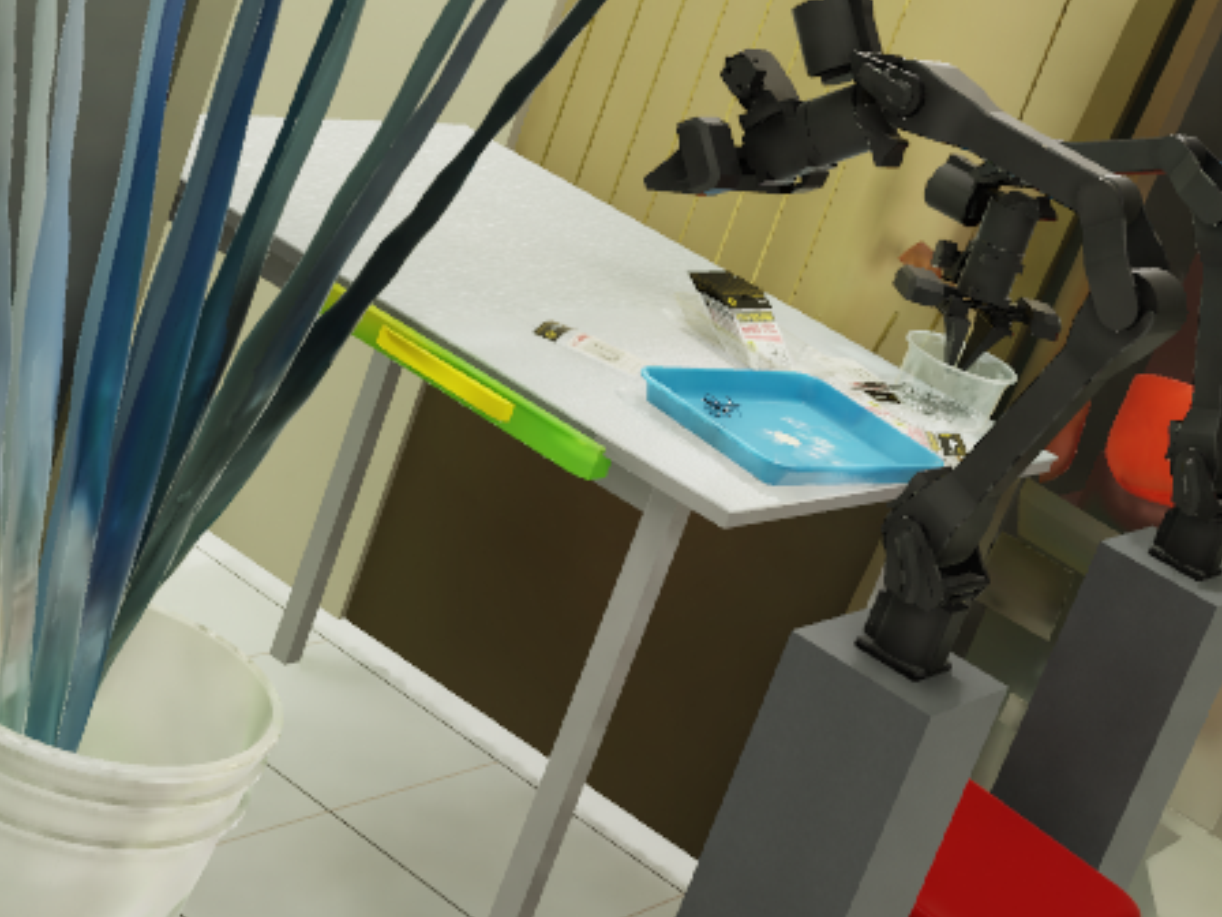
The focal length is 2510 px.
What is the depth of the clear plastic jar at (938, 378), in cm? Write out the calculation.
Actual span ≈ 11.2 cm
Endpoints: (903, 364), (998, 401)
Apparent span = √((998 − 903)² + (401 − 364)²) = 102 px
Distance from the camera = focal length × actual span / apparent span = 2510 × 11.2 / 102 = 275.6 cm
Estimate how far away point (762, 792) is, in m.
2.061
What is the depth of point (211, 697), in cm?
244.4
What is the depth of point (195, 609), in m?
3.374
